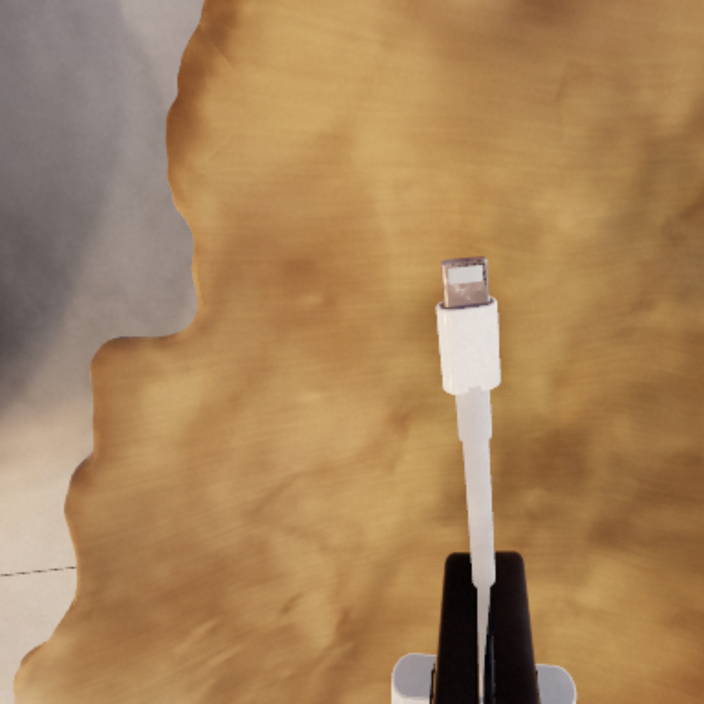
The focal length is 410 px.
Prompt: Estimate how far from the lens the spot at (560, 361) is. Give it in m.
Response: 0.091

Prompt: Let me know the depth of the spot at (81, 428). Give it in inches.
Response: 6.7

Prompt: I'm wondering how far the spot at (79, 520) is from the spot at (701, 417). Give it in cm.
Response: 13.4

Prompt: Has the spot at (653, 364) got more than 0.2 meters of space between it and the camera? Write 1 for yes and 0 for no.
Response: 0

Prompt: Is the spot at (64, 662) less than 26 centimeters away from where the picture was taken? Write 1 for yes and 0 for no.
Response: 1

